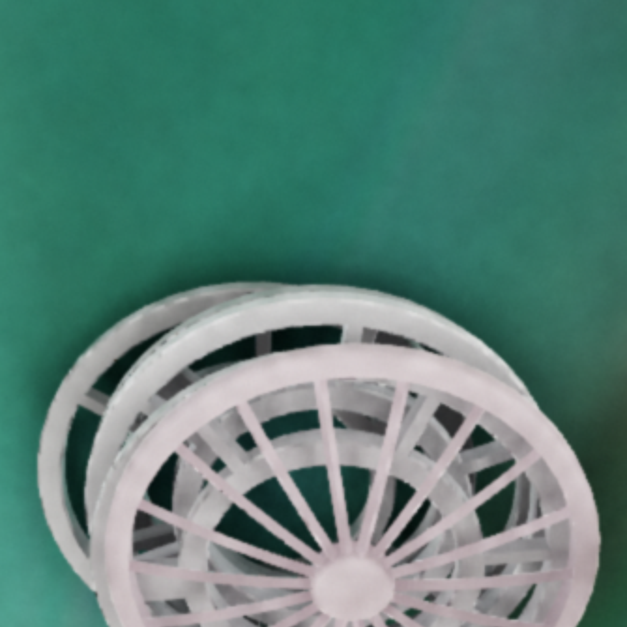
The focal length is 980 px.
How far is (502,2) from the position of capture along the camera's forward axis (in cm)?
9.9

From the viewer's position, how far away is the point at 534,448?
95mm

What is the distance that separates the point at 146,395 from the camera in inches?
3.95

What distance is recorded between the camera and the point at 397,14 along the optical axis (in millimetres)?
99

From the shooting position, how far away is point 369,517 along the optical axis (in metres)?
0.096

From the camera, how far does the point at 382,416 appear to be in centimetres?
10.2

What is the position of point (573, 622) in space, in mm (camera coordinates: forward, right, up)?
(104, 28, -34)

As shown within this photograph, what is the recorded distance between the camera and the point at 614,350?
0.376 feet

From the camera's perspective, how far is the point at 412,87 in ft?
0.334

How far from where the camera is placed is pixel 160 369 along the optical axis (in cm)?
9.9
